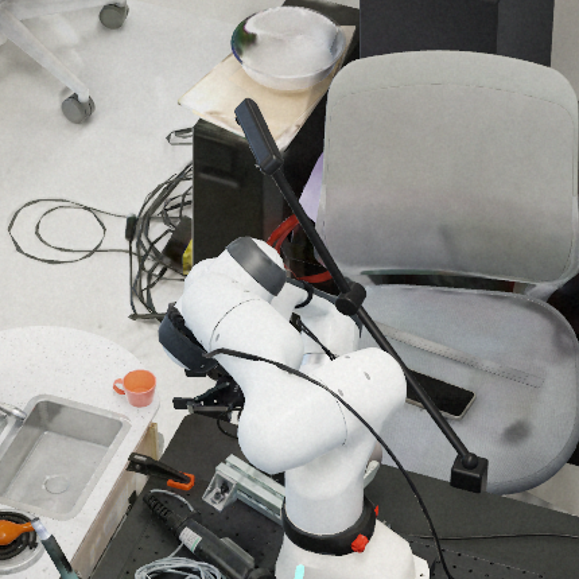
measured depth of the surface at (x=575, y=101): 437 cm
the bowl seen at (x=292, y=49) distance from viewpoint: 499 cm
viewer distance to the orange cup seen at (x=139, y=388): 428 cm
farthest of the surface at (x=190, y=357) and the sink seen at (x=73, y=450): the sink seen at (x=73, y=450)
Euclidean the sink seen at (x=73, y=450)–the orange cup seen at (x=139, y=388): 15 cm
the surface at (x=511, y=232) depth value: 451 cm
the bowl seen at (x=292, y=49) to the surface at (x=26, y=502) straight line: 123 cm
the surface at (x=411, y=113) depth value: 444 cm
